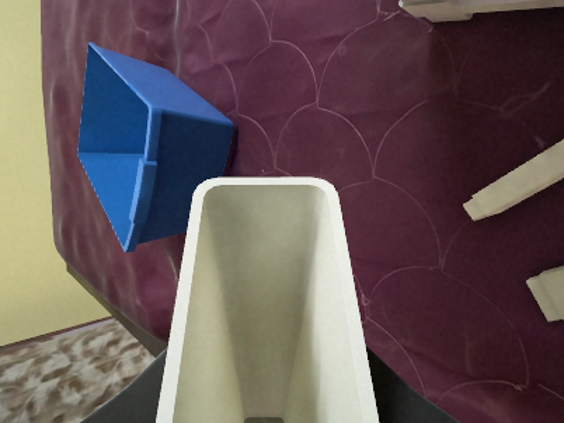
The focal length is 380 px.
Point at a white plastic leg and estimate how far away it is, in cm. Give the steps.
Location: (524, 178)
Endpoints: (541, 153), (558, 180)
Apparent span = sqrt((558 - 541)^2 + (180 - 153)^2) = 32 px
Actual span: about 2.4 cm
Depth = focal length * actual span / apparent span = 380 * 2.4 / 32 = 28.5 cm
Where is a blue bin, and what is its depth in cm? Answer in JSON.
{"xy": [142, 177], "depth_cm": 49.0}
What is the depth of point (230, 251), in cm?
6.8
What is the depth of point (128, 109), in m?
0.782
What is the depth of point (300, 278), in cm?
7.4
